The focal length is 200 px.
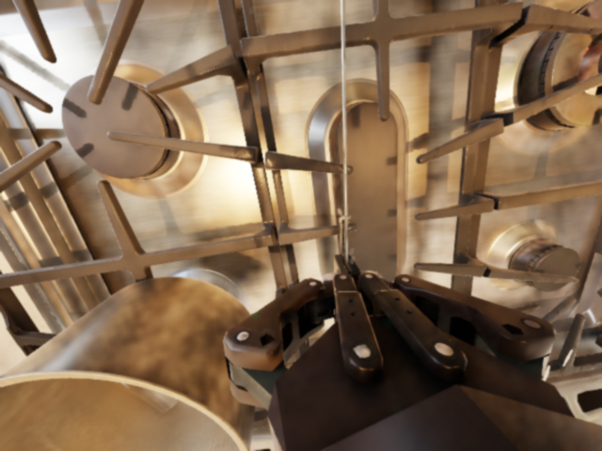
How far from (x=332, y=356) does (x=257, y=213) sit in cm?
20.9

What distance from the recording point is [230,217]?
0.851 ft

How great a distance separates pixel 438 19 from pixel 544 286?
0.34 meters

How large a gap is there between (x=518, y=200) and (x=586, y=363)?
0.28m

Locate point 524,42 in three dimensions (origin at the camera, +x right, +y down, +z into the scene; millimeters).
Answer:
(239, -196, 218)

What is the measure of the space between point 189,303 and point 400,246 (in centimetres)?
25.8

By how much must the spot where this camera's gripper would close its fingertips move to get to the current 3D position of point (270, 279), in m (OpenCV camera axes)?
(-0.076, 0.043, 0.122)

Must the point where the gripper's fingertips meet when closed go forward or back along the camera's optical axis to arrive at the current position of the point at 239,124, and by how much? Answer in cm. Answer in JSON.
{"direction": "forward", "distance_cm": 6.3}

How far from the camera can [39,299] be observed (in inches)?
9.09

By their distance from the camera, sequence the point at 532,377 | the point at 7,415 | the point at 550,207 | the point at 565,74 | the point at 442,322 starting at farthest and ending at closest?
the point at 550,207 → the point at 565,74 → the point at 7,415 → the point at 442,322 → the point at 532,377

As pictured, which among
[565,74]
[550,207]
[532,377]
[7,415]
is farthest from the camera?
[550,207]

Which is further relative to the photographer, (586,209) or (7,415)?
(586,209)

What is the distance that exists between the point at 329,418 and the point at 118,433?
0.859 ft

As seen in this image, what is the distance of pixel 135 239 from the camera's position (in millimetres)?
187

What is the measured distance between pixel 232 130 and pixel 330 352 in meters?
0.24

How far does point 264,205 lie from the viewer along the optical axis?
20.9 centimetres

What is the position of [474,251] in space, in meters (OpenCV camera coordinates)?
(0.206, 0.031, 0.243)

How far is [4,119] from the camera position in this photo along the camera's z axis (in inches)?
8.03

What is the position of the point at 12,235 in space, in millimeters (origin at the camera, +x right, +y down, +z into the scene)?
(-296, 10, 209)

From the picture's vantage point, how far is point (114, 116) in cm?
18.5

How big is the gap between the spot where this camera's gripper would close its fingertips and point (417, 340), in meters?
0.10

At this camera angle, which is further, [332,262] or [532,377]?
[332,262]

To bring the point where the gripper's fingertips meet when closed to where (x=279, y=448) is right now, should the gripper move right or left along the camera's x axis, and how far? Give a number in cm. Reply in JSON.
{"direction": "left", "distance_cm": 3.8}

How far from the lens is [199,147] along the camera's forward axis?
164 mm

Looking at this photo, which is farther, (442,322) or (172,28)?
(172,28)

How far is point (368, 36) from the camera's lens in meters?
0.15

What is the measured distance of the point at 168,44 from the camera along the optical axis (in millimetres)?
204
